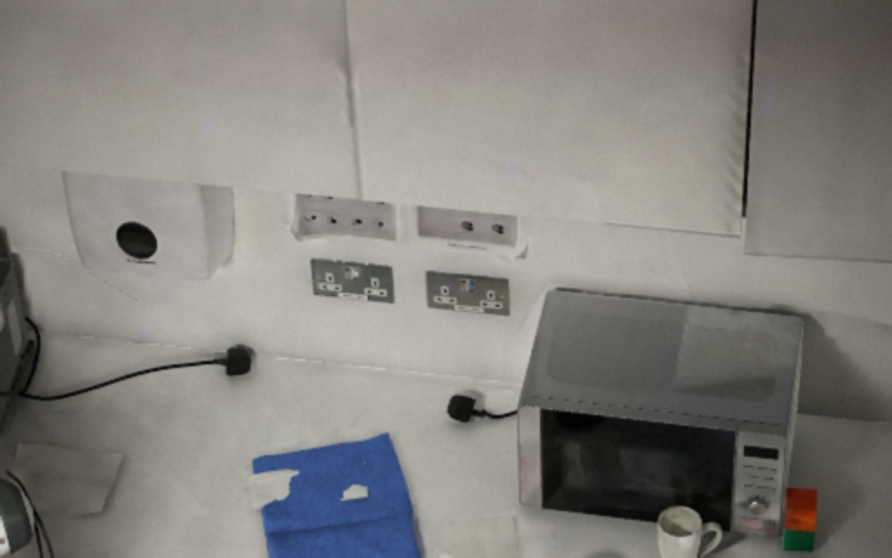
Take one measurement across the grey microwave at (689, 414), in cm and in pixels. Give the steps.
Real size ~ 44.6 cm
Edges: (519, 395), (794, 427)
Size in pixels = sqrt((794 - 519)**2 + (427 - 395)**2) = 277 px
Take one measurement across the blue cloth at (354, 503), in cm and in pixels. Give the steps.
Real size ~ 25.1 cm
Edges: (263, 520), (409, 494)
Size in pixels = sqrt((409 - 263)**2 + (520 - 494)**2) = 148 px
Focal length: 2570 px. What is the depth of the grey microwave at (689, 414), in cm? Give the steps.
Depth = focal length * real size / size in pixels = 2570 * 44.6 / 277 = 413.8 cm
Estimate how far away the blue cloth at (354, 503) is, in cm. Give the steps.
Depth = focal length * real size / size in pixels = 2570 * 25.1 / 148 = 435.9 cm
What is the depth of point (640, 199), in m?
3.849
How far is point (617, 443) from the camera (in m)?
4.169
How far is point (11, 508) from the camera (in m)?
3.616
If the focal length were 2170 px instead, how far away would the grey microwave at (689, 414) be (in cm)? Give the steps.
Depth = focal length * real size / size in pixels = 2170 * 44.6 / 277 = 349.4 cm
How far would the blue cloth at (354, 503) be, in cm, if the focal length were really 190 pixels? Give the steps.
Depth = focal length * real size / size in pixels = 190 * 25.1 / 148 = 32.2 cm
